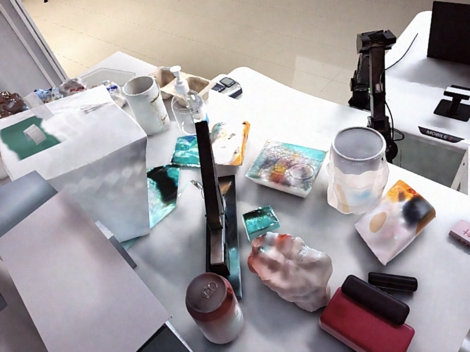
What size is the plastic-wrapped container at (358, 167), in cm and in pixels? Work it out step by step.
True size: about 15.4 cm
Edge pixels: (355, 126), (360, 214)
Size in the image = sqrt((360 - 355)^2 + (214 - 126)^2) = 88 px
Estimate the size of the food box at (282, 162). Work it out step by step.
True size: about 12.9 cm
Edge pixels: (257, 155), (318, 174)
Size in the image = sqrt((318 - 257)^2 + (174 - 155)^2) = 64 px
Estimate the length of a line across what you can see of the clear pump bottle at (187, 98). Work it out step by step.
True size: about 6.9 cm
Edge pixels: (171, 103), (199, 95)
Size in the image = sqrt((199 - 171)^2 + (103 - 95)^2) = 29 px
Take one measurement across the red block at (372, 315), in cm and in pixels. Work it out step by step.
True size: about 8.9 cm
Edge pixels: (354, 349), (386, 292)
Size in the image = sqrt((386 - 354)^2 + (349 - 292)^2) = 65 px
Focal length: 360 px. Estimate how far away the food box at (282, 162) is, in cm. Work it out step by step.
Depth = focal length * true size / size in the image = 360 * 12.9 / 64 = 72.6 cm
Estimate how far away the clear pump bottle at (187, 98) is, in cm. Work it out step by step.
Depth = focal length * true size / size in the image = 360 * 6.9 / 29 = 85.7 cm
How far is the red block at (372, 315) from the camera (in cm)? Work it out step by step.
Depth = focal length * true size / size in the image = 360 * 8.9 / 65 = 49.3 cm
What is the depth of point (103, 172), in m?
0.59
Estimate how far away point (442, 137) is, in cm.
118.8
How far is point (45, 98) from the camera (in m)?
0.98
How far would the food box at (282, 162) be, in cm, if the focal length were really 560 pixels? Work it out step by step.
Depth = focal length * true size / size in the image = 560 * 12.9 / 64 = 112.9 cm
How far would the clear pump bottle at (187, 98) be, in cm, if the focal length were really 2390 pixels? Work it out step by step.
Depth = focal length * true size / size in the image = 2390 * 6.9 / 29 = 568.7 cm
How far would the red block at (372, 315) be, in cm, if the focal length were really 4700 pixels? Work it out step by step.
Depth = focal length * true size / size in the image = 4700 * 8.9 / 65 = 643.5 cm
